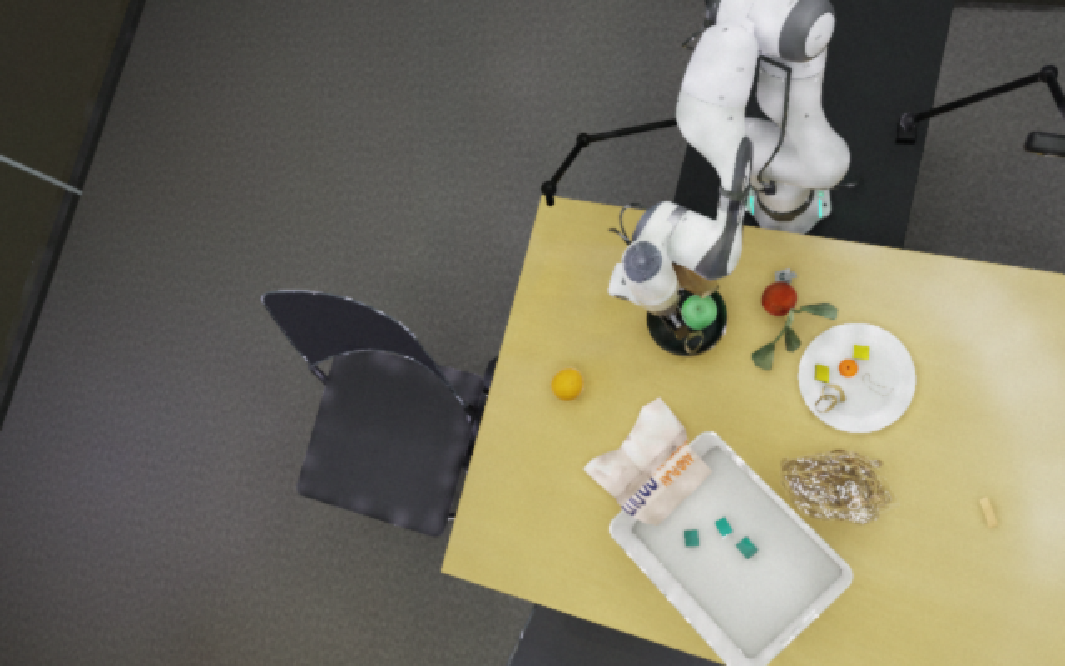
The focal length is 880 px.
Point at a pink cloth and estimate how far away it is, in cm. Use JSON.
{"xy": [658, 447], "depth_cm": 188.5}
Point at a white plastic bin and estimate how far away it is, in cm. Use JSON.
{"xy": [703, 586], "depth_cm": 180.4}
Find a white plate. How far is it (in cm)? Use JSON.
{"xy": [872, 407], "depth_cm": 177.7}
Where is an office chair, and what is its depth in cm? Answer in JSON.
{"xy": [400, 420], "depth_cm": 240.1}
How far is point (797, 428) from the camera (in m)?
1.815
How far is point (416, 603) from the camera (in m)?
3.045
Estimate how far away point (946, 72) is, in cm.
285.9
